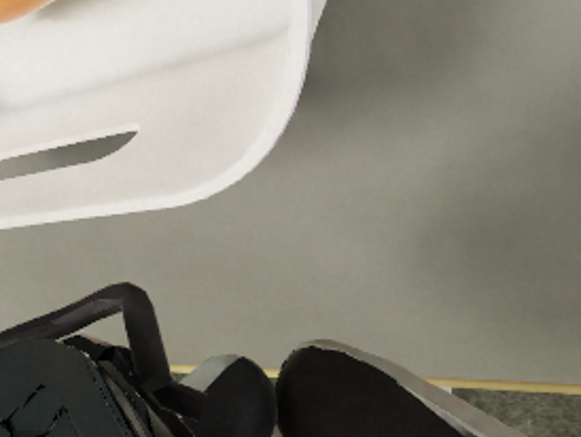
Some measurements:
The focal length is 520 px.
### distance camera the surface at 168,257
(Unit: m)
0.247 meters

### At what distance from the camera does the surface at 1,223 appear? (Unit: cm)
12.2 centimeters

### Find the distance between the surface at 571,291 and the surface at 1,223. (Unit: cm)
19.3 centimeters

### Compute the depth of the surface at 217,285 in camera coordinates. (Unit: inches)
9.8 inches

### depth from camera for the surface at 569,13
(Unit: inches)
6.1 inches

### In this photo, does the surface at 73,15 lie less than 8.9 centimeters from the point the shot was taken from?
No

